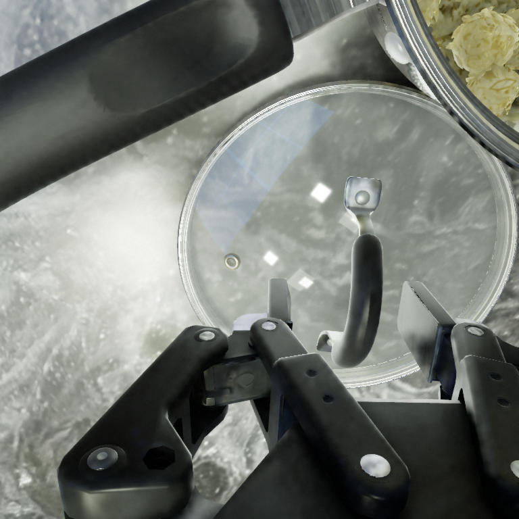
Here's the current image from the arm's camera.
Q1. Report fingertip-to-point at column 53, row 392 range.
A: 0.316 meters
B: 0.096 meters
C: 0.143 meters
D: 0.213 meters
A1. D

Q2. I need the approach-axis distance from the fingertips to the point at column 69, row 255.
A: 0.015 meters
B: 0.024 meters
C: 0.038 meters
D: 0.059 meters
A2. D

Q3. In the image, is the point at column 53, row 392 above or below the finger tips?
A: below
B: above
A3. A

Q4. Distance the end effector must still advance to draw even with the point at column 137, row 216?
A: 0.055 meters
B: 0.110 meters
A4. A

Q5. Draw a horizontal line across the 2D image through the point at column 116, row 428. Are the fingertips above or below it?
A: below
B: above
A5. B

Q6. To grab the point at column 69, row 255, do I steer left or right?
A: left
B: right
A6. A

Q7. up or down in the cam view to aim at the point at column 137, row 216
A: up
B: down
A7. A

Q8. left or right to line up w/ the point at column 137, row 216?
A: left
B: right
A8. A

